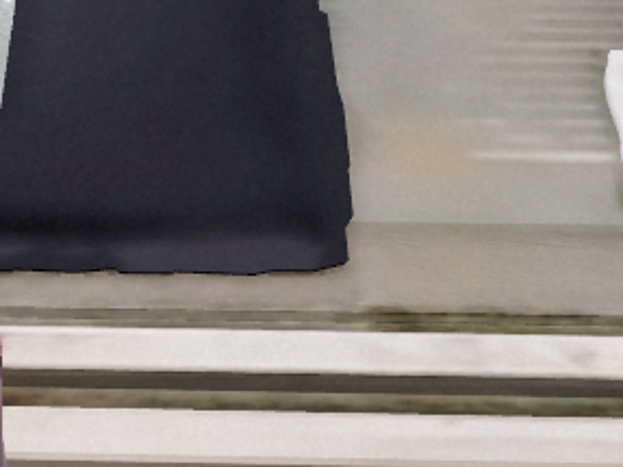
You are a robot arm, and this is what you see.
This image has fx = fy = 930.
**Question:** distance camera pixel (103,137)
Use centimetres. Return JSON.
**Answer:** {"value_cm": 41.9}

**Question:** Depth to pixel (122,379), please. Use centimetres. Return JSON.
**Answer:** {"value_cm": 33.1}

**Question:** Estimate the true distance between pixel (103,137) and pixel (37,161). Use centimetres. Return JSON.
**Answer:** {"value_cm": 3.2}

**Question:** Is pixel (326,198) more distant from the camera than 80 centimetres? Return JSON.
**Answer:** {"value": false}

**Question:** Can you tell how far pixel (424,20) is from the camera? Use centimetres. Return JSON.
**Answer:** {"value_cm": 49.0}

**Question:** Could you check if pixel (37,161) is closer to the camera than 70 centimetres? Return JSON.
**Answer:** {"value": true}

